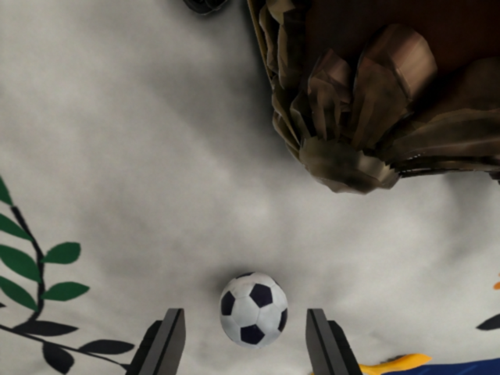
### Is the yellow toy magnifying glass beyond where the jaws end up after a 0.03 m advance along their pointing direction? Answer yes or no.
yes

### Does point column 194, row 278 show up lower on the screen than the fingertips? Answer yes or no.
No.

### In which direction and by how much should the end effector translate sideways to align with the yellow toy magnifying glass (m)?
0.117 m right.

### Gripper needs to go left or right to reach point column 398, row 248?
It's right for point column 398, row 248.

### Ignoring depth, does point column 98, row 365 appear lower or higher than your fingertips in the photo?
In the photo, point column 98, row 365 appears lower than the fingertips.

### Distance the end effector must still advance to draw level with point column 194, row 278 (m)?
Estimated 0.021 m.

